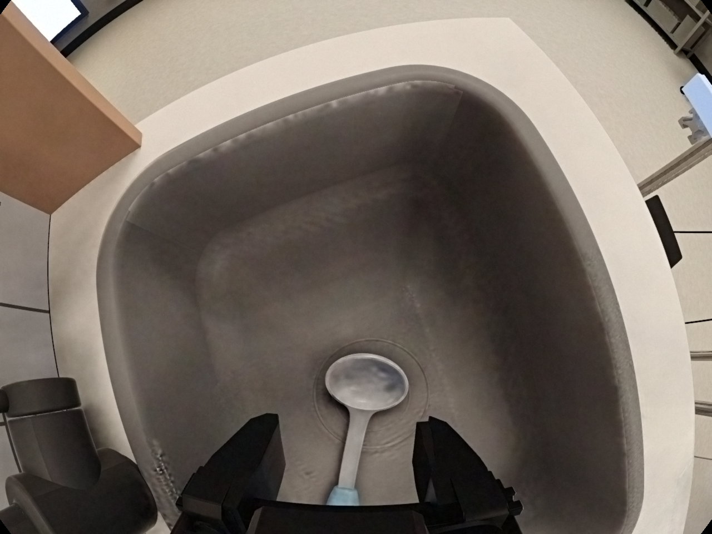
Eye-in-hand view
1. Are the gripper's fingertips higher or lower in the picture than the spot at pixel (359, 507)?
In the picture, the gripper's fingertips appear higher than the spot at pixel (359, 507).
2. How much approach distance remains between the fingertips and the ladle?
The approach-axis offset between the TCP and the ladle is 3.8 centimeters.
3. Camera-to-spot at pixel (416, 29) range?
The estimated depth of the spot at pixel (416, 29) from the camera is 10.9 centimeters.
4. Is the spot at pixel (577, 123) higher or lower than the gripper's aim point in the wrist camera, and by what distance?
To bring the jaws onto the spot at pixel (577, 123) vertically in the wrist view, the gripper should travel 12.8 centimeters up.
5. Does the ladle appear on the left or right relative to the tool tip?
Aligning the TCP with the ladle requires a shift to the right.
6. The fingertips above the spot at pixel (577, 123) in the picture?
No.
